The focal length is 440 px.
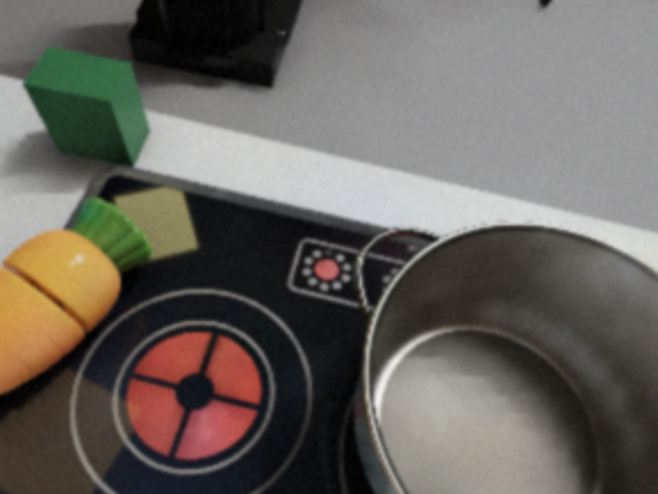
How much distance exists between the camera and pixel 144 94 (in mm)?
432

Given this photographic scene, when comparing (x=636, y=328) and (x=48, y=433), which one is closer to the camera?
(x=48, y=433)

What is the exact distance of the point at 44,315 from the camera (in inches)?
5.44

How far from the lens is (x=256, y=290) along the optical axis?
19.0 cm

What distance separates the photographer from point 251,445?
5.94 inches

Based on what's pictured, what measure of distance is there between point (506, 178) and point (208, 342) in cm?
34.1

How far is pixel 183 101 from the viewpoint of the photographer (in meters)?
0.434

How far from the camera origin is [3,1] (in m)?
0.485

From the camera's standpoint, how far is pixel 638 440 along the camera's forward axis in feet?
0.536

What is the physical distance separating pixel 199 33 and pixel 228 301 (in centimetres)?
32.6

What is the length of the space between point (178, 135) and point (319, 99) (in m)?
0.238

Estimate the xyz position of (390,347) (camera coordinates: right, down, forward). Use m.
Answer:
(0.023, 0.045, 0.180)

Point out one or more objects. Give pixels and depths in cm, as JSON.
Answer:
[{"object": "carrot", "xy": [42, 299], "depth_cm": 13.9}, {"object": "green block", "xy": [83, 99], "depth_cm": 19.8}, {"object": "silver metal pot", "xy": [565, 376], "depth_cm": 18.5}]

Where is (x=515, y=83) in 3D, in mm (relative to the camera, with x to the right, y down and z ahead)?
(186, -154, 513)

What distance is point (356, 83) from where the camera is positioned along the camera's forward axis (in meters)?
0.480

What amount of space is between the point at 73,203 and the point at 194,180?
0.188 ft
